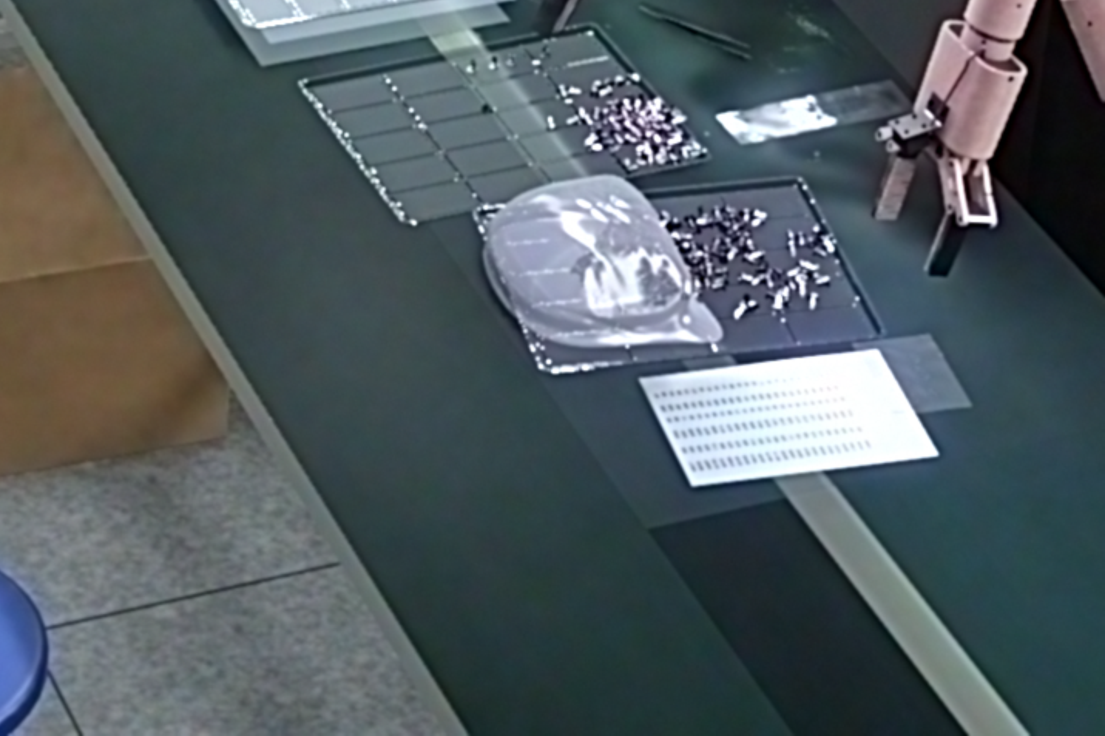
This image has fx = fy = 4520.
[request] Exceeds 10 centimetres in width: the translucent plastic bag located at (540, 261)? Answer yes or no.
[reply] Yes
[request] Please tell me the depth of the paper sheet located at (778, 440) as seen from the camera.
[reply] Roughly 370 centimetres
